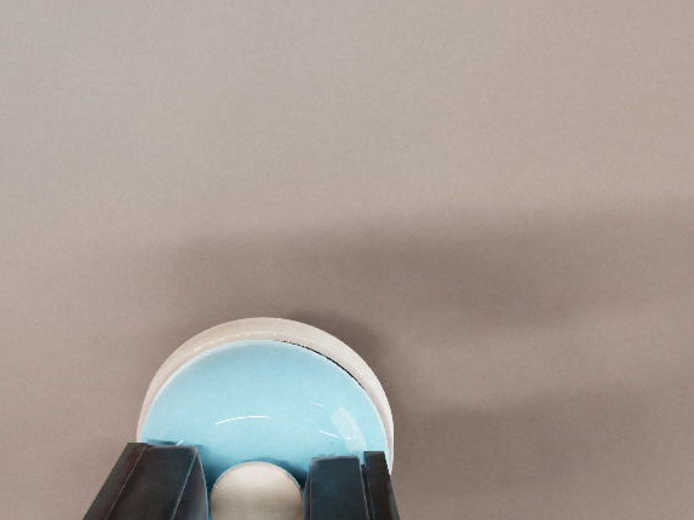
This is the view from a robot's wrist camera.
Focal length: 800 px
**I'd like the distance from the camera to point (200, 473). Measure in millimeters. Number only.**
160

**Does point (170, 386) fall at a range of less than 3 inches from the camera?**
No

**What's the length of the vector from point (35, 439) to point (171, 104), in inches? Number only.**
4.4

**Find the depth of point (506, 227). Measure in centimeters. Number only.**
23.3

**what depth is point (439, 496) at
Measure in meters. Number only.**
0.244

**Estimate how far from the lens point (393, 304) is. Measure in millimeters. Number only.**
233

